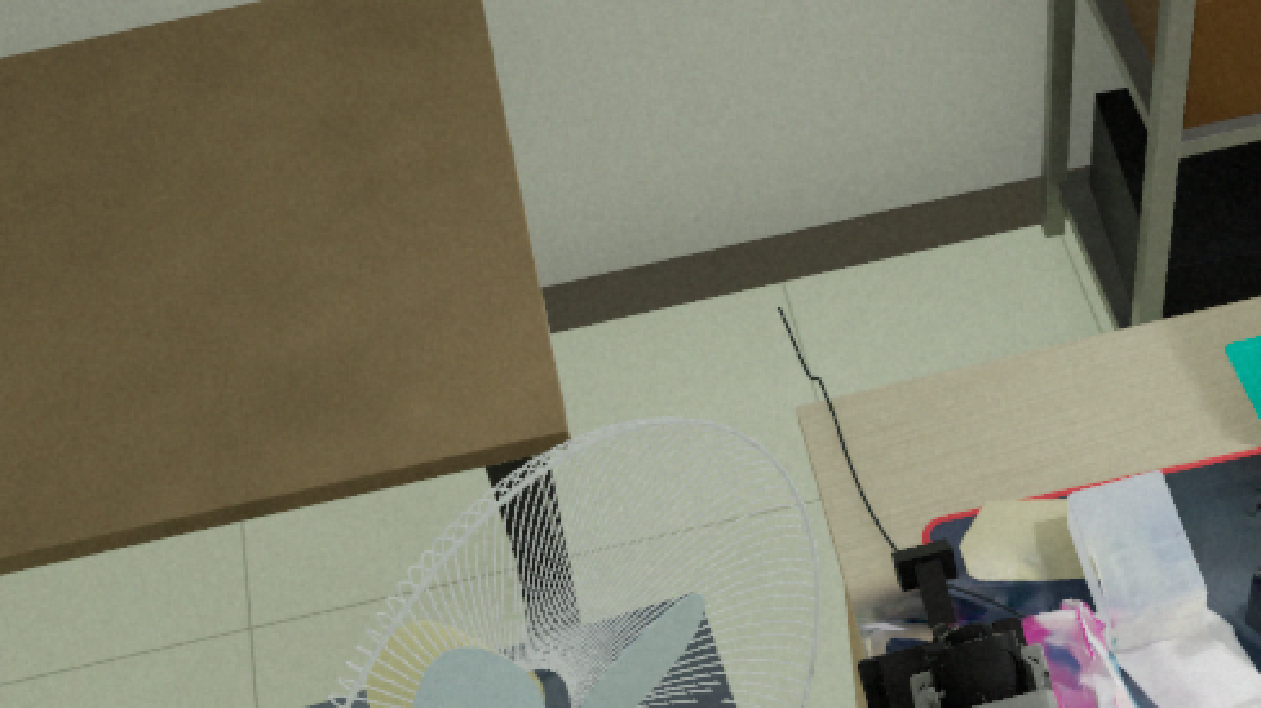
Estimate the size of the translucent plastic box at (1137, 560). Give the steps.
Physical span ≈ 14.4 cm
Edges: (1112, 483), (1164, 640)
Span in the image = √((1164 - 1112)² + (640 - 483)²) = 165 px
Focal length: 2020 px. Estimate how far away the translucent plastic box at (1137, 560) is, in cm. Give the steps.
Distance = focal length × physical span / span in the image = 2020 × 14.4 / 165 = 176.3 cm
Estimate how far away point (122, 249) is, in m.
2.178
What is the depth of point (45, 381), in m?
2.083
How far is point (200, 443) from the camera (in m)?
2.012
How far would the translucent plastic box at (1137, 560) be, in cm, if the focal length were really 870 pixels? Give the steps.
Distance = focal length × physical span / span in the image = 870 × 14.4 / 165 = 75.9 cm
